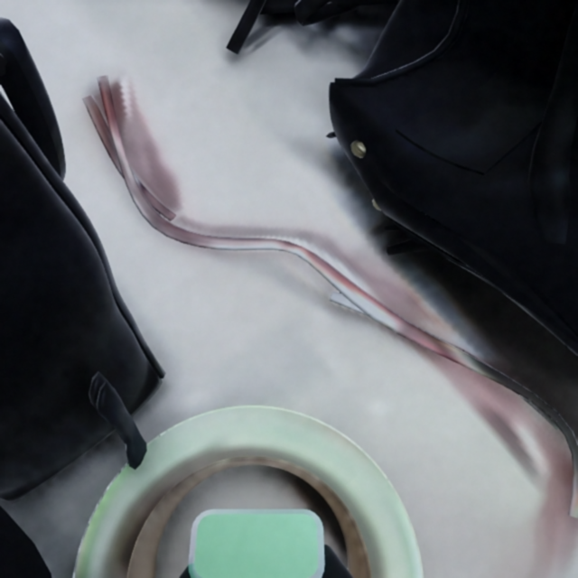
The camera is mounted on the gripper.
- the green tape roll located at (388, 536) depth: 189 millimetres
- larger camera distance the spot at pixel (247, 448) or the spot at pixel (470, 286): the spot at pixel (470, 286)
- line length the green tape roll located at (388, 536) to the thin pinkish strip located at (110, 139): 226 millimetres
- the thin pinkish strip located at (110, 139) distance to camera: 292 millimetres
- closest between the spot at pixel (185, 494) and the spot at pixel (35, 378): the spot at pixel (35, 378)
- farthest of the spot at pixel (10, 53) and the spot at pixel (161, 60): the spot at pixel (161, 60)
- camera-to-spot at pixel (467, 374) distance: 262 millimetres
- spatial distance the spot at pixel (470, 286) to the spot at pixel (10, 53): 214 millimetres
